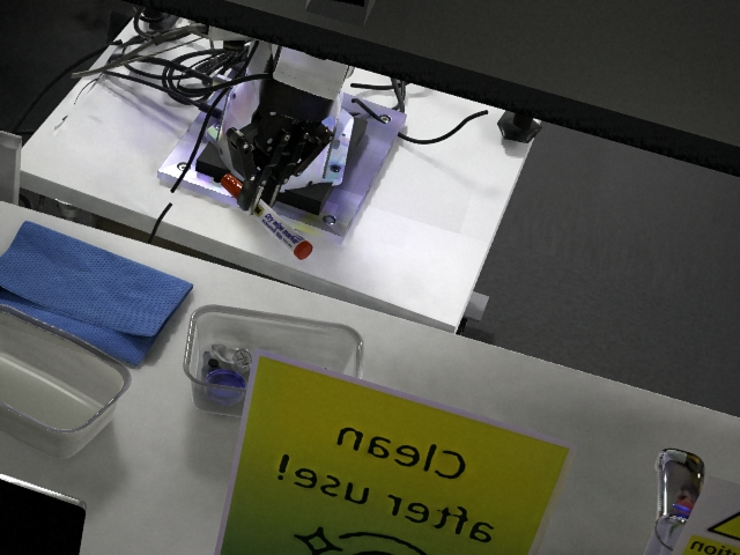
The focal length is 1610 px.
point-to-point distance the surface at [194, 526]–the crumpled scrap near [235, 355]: 0.7 ft
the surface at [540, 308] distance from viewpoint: 10.5 ft
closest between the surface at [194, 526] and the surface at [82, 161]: the surface at [194, 526]
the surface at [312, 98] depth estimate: 5.1 ft
